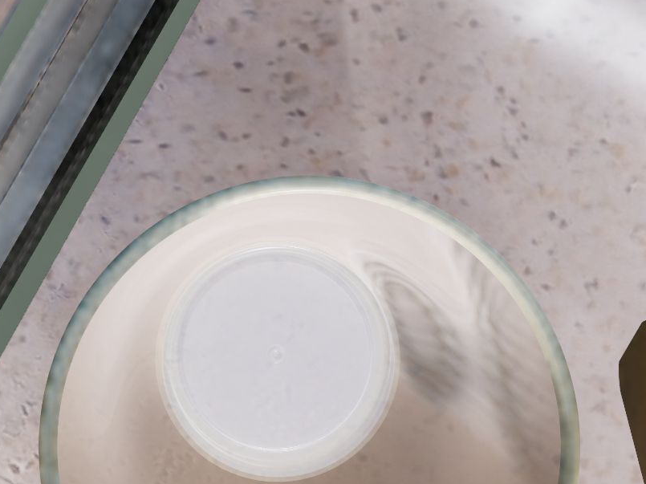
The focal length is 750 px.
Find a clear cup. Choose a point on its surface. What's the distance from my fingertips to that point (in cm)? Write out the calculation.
Where the fingertips would meet: pixel (292, 342), depth: about 10.7 cm
Clear cup: pixel (220, 368), depth: about 17.2 cm
Forward = object depth - fingertip depth = 17.2 - 10.7 = 6.5 cm
Right of the fingertips: about -1.2 cm
Down from the fingertips: about 1.6 cm
Distance = sqrt(forward^2 + right^2 + down^2) = sqrt(6.5^2 + (-1.2)^2 + 1.6^2) = 6.8 cm
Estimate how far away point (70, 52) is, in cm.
24.0
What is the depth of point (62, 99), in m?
0.23
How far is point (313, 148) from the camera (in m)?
0.18
